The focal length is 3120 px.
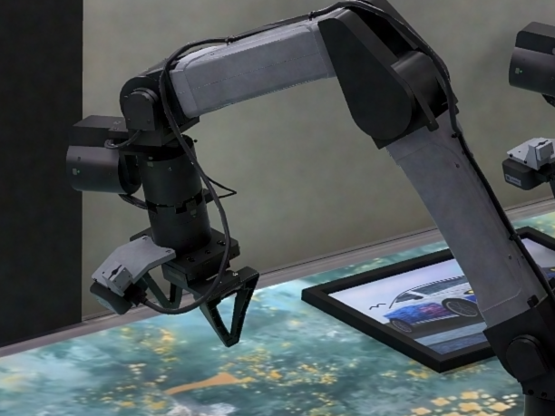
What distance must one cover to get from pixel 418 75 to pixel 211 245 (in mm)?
309

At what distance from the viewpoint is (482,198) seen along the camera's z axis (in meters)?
2.859

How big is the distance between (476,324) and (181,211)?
382 millimetres

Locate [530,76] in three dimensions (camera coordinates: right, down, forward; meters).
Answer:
(0.273, -0.142, 3.373)

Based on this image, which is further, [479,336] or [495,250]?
[479,336]

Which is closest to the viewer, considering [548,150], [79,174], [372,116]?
[372,116]

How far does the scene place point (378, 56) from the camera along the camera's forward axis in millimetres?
2826

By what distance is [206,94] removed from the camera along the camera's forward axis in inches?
115.57

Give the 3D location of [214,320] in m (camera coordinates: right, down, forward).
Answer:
(-0.061, 0.109, 3.036)

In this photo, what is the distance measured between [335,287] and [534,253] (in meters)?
0.249

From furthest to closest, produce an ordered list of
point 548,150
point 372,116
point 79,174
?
point 548,150, point 79,174, point 372,116

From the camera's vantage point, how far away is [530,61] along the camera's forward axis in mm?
3370

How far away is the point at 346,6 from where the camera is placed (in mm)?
2891

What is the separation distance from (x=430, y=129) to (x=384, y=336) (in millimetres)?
394

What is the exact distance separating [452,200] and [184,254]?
12.05 inches

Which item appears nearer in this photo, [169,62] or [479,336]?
[169,62]

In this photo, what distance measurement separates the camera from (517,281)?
2853 mm

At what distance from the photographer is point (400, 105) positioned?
2.826 meters

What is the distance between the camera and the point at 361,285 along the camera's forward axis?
3306 mm

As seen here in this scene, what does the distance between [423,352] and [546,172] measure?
0.301 meters

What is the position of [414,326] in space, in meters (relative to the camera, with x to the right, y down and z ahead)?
(0.141, 0.122, 3.206)

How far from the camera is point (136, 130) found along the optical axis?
296.7cm
